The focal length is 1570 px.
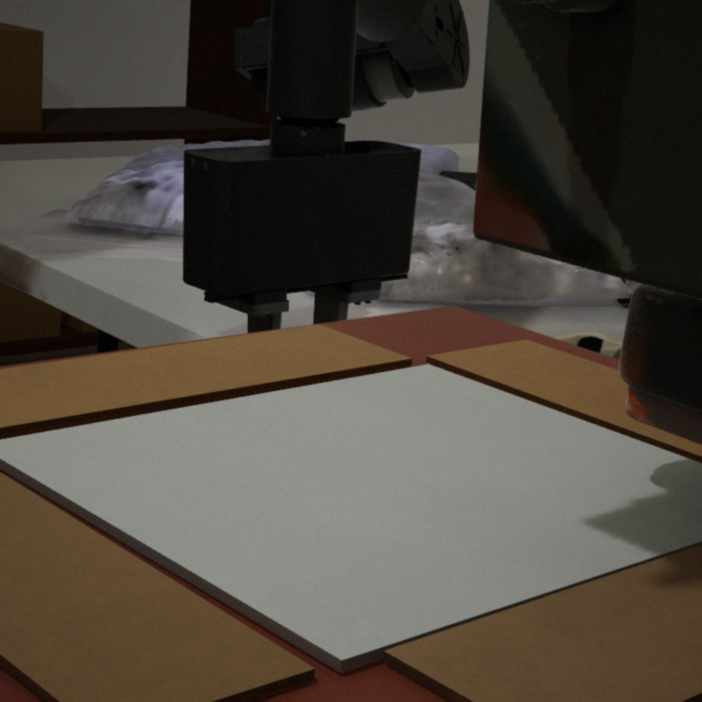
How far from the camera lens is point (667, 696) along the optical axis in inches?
15.47

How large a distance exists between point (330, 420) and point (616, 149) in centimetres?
21.8

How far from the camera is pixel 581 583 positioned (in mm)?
458

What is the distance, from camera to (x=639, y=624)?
433mm

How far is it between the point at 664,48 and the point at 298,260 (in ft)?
1.65

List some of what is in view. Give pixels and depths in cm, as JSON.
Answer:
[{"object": "brown strip", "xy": [113, 388], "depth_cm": 60.8}, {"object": "white square sheet", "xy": [418, 456], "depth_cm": 55.4}]

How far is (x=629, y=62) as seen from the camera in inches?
15.40

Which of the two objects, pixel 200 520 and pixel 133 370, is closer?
pixel 200 520

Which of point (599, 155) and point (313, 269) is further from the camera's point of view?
point (313, 269)

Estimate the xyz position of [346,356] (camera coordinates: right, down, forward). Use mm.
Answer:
(-2, 2, 678)

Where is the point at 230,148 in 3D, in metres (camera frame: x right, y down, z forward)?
(-0.067, -0.113, 0.876)

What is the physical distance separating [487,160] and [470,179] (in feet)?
4.17

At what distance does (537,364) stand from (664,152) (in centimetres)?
30.6

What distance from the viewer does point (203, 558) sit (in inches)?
17.83

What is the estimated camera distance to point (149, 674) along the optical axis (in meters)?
0.38

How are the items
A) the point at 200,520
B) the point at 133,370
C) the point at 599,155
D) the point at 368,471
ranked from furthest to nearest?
the point at 133,370, the point at 368,471, the point at 200,520, the point at 599,155

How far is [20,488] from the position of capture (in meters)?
0.50

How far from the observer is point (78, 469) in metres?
0.52
